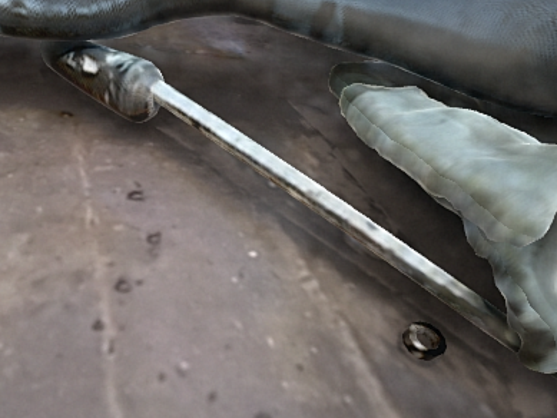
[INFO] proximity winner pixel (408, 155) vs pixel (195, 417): Pixel (195, 417)
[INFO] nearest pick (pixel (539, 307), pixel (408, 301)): Pixel (539, 307)
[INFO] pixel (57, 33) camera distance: 13.9 cm
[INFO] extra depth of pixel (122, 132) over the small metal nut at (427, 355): 3.3 cm
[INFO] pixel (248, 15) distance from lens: 15.1 cm
